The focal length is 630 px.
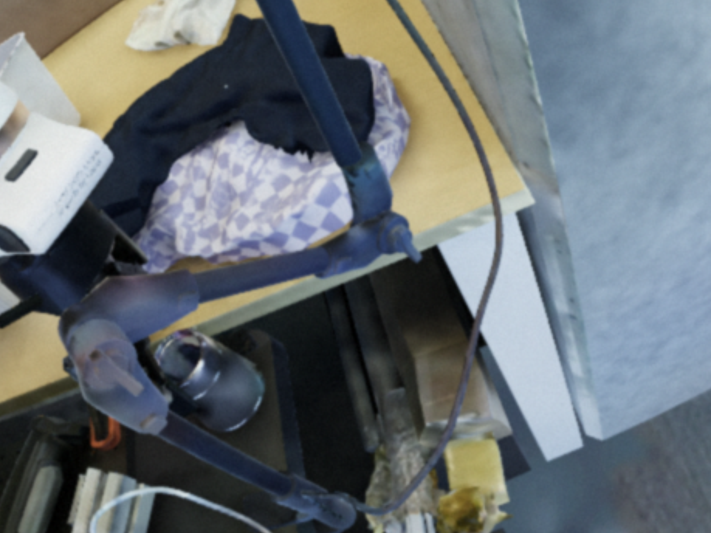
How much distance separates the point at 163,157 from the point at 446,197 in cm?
27.8

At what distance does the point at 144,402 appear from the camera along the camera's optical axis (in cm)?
26.8

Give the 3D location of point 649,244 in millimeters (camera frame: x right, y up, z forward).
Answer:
(306, 20, 607)

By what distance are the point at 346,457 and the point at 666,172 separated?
95.7 centimetres

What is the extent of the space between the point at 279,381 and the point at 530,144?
0.27 metres

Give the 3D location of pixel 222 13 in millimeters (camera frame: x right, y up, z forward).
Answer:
(-200, 365, 854)

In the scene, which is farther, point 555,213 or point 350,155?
point 555,213

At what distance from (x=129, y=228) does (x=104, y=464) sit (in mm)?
203

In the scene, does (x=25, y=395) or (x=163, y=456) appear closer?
(x=163, y=456)

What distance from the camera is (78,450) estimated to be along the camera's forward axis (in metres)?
0.51

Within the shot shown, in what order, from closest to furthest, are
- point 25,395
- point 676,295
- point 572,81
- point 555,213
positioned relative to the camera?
point 572,81
point 555,213
point 25,395
point 676,295

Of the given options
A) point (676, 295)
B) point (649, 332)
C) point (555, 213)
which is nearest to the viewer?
point (555, 213)

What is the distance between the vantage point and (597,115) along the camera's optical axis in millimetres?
454

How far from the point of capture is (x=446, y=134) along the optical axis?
559mm

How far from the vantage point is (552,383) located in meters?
0.83

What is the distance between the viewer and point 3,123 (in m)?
0.28

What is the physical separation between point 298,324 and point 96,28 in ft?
2.70

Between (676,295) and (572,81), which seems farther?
(676,295)

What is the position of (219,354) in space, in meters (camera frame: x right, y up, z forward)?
(-0.099, -0.064, 0.447)

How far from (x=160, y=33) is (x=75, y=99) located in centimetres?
18.5

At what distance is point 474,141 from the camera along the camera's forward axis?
0.29 meters

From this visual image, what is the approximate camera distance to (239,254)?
1.837ft

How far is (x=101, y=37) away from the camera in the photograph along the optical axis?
3.359 ft
